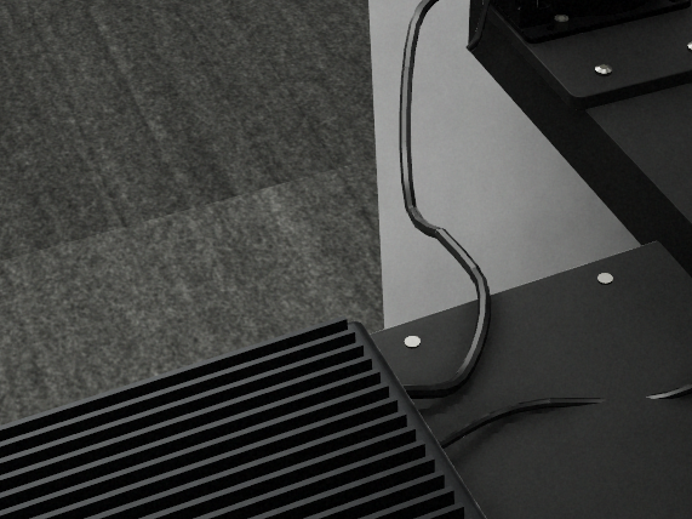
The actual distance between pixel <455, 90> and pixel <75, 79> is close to 3.4 ft.
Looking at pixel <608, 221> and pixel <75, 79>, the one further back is pixel <75, 79>.
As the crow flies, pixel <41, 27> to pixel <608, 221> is 3.7 ft.
